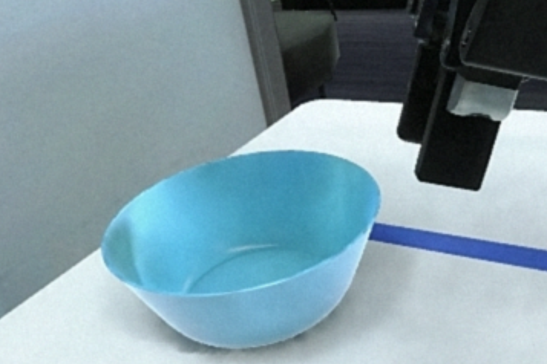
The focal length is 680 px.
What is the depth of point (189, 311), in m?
0.37
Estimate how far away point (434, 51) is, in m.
0.25
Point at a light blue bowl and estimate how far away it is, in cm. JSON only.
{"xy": [224, 253], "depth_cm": 50.4}
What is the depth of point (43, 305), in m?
0.49
